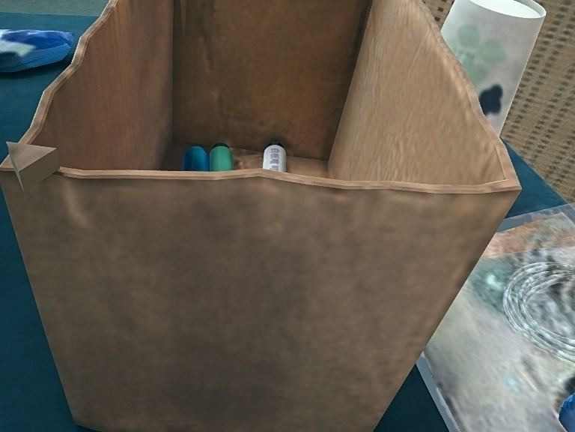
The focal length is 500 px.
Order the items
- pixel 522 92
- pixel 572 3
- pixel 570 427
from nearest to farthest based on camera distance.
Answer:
1. pixel 570 427
2. pixel 572 3
3. pixel 522 92

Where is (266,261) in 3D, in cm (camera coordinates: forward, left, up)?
(14.6, 0.6, -1.3)

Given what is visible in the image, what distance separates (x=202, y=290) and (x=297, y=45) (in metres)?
0.230

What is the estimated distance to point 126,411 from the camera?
20.7 centimetres

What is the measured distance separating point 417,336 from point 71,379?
0.430ft

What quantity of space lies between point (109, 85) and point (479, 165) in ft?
0.486

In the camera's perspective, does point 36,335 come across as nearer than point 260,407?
No

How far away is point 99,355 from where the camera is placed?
0.180m

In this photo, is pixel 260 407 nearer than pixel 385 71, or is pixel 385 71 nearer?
pixel 260 407

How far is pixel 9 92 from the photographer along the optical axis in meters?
0.407

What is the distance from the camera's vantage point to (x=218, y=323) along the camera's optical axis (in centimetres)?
16.6

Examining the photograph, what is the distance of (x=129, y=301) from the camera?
6.23 inches

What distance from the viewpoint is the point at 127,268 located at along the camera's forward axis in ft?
0.482

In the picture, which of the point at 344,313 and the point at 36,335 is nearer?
the point at 344,313

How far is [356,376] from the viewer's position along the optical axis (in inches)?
7.28

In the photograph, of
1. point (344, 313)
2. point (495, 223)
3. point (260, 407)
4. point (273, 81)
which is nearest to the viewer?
point (495, 223)

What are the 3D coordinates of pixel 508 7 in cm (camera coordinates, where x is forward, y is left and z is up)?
(31.1, -13.7, 12.9)

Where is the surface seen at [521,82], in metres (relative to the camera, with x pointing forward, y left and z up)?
(0.969, -0.453, 0.257)

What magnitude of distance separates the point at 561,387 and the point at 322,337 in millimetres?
178

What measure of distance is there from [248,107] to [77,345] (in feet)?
0.760

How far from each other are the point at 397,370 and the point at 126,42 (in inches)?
7.11

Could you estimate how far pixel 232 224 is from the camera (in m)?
0.135

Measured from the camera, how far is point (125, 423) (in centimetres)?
21.4
